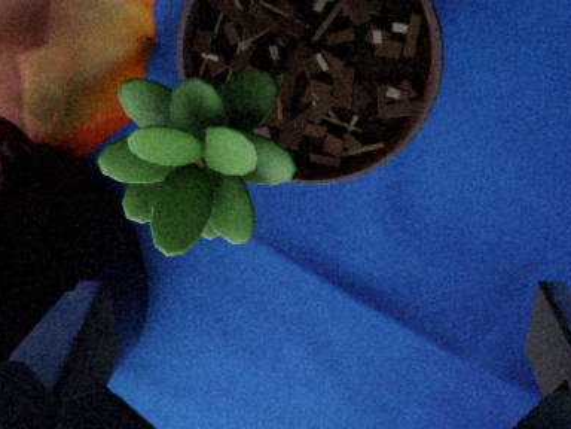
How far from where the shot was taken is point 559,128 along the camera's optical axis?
1.313 ft

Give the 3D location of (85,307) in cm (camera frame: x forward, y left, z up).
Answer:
(14.7, 4.1, -1.9)

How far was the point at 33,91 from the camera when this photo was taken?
42.4 centimetres

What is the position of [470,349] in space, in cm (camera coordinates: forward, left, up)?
(47.9, -12.6, -9.2)

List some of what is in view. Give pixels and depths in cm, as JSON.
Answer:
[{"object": "plant", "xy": [207, 140], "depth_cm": 24.4}]

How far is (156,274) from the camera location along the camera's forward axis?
478mm

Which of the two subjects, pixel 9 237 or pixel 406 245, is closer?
pixel 9 237

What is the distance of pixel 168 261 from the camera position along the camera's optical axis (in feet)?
1.549

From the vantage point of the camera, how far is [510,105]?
397mm

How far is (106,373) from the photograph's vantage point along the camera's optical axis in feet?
0.504

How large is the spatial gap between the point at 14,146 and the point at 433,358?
0.302 meters

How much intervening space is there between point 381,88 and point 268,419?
0.313 meters

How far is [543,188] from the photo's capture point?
418 mm

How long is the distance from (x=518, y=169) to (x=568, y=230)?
5.3 cm

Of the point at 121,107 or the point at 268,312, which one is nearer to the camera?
the point at 121,107

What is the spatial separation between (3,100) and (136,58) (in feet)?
0.291

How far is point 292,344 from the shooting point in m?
0.495

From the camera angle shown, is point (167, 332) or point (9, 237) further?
point (167, 332)
